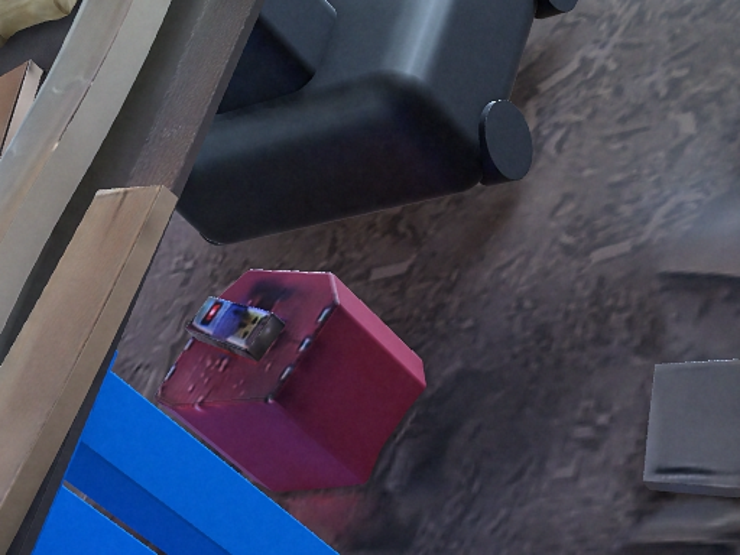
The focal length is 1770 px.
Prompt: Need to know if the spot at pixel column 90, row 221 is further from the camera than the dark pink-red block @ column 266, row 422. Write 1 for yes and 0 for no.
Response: 0

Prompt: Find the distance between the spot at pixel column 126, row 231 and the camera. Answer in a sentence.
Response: Seen from the camera, the spot at pixel column 126, row 231 lies at a depth of 1.12 meters.

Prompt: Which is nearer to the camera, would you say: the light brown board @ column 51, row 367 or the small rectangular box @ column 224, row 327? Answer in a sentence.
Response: Depth-wise, of the light brown board @ column 51, row 367 and the small rectangular box @ column 224, row 327, the nearer is the light brown board.

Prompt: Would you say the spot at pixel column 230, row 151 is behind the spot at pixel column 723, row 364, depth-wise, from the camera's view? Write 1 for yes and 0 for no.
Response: 1

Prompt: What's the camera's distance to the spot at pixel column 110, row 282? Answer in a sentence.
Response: In this image, the depth of the spot at pixel column 110, row 282 is roughly 1.09 meters.

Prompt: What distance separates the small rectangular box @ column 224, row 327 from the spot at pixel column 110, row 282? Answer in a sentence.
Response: Measured point to point, the small rectangular box @ column 224, row 327 and the spot at pixel column 110, row 282 are 0.90 meters apart.

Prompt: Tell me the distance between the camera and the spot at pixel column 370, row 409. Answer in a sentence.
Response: Along the camera's viewing axis, the spot at pixel column 370, row 409 is 1.98 meters out.

